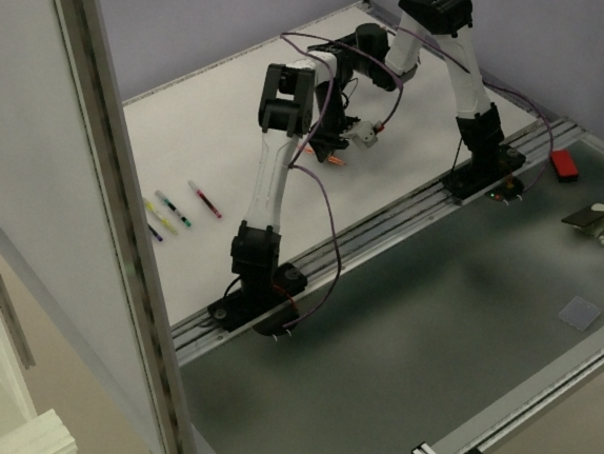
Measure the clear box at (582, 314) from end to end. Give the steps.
Physical size ≈ 5.6 cm
Edges: (567, 305), (592, 320)
Size in pixels = √((592 − 567)² + (320 − 305)²) = 29 px
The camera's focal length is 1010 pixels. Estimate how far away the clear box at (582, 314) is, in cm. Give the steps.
Distance from the camera = focal length × physical size ÷ size in pixels = 1010 × 5.6 ÷ 29 = 195.0 cm
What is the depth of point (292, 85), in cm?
195.9
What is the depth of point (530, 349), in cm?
189.6
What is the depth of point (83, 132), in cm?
122.5
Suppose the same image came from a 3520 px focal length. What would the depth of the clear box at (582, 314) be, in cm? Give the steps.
Distance from the camera = focal length × physical size ÷ size in pixels = 3520 × 5.6 ÷ 29 = 679.7 cm
